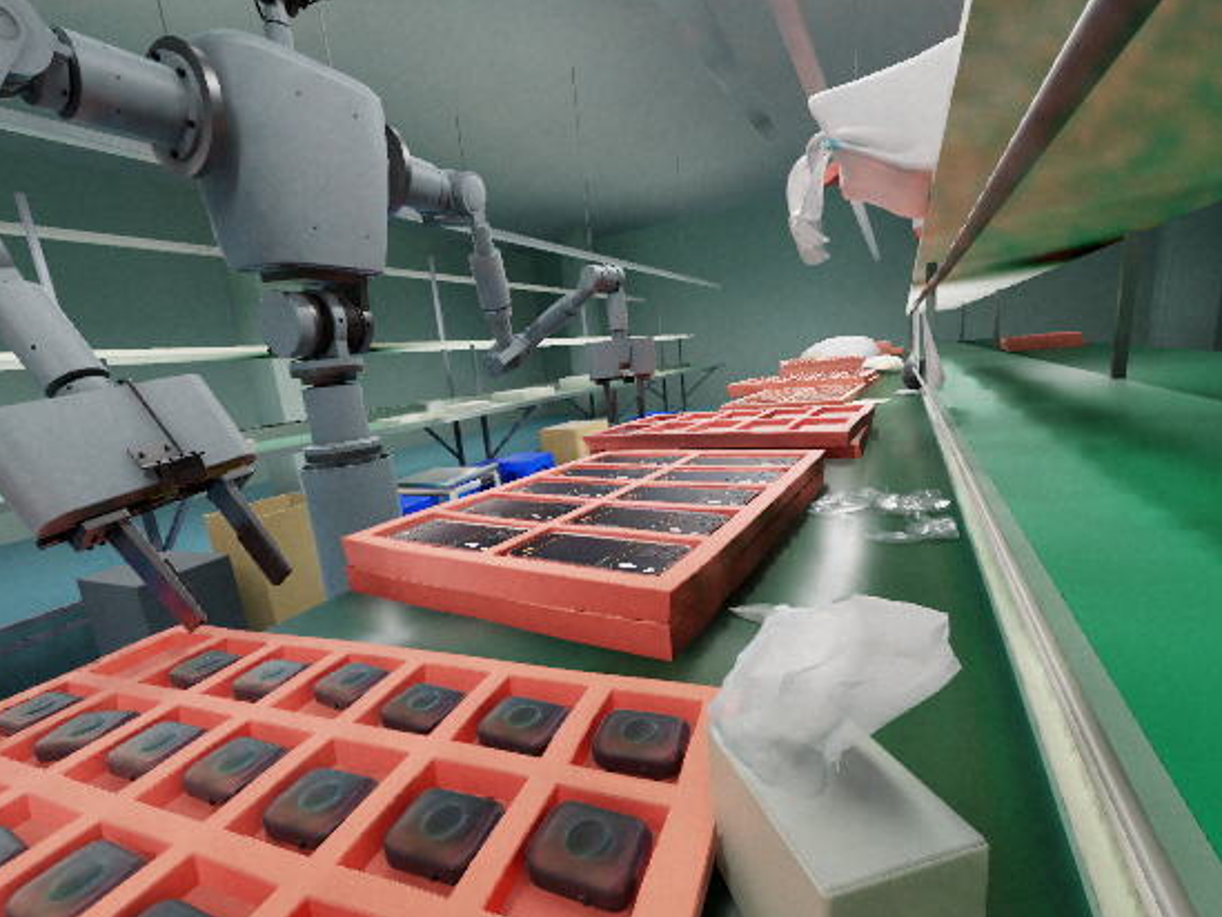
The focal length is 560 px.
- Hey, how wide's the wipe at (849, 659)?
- 7.5 cm
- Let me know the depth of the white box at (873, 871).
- 15.6 cm
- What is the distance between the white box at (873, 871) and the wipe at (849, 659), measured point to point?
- 6.2 cm
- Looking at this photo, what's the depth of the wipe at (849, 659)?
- 14.9 cm
